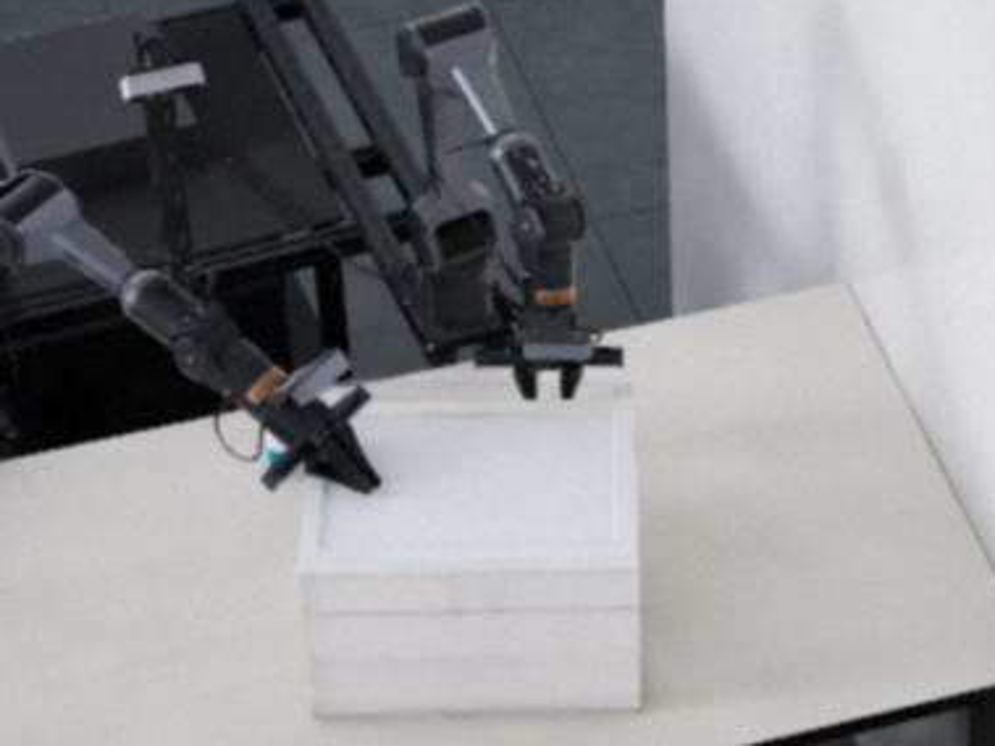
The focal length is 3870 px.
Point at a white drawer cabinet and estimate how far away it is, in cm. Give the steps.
Location: (408, 584)
Endpoints: (299, 550), (637, 545)
Span in pixels = sqrt((637 - 299)^2 + (550 - 545)^2) = 338 px
Actual span: about 35.0 cm
Depth = focal length * actual span / span in pixels = 3870 * 35.0 / 338 = 400.7 cm
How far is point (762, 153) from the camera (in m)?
4.998
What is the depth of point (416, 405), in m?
4.181
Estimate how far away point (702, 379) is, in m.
4.575
